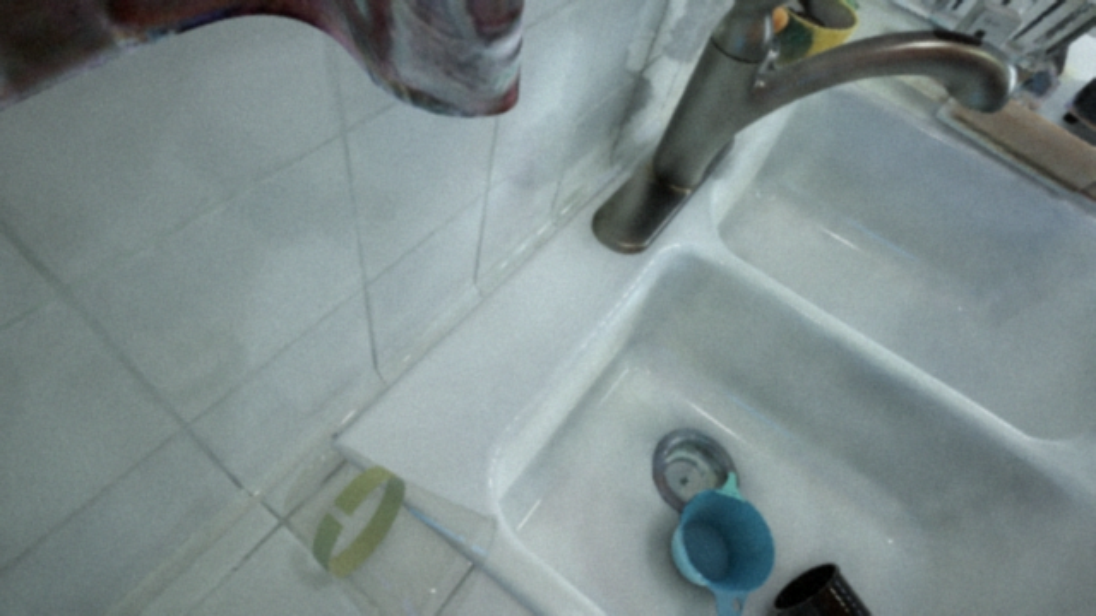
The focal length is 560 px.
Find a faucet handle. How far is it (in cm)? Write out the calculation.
Position in the image: (742, 36)
Edge pixels: (726, 13), (773, 33)
Size in the image = √((773 − 726)² + (33 − 13)²) = 51 px
Actual size ≈ 4.2 cm
Distance = focal length × actual size / size in the image = 560 × 4.2 / 51 = 46.1 cm
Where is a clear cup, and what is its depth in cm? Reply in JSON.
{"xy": [415, 553], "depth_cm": 28.2}
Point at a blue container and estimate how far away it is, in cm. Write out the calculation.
Position in the image: (709, 524)
Edge pixels: (685, 576), (766, 523)
Size in the image = √((766 − 685)² + (576 − 523)²) = 97 px
Actual size ≈ 9.7 cm
Distance = focal length × actual size / size in the image = 560 × 9.7 / 97 = 56.0 cm
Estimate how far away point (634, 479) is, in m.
0.62
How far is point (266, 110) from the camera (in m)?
0.19
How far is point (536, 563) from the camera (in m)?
0.37
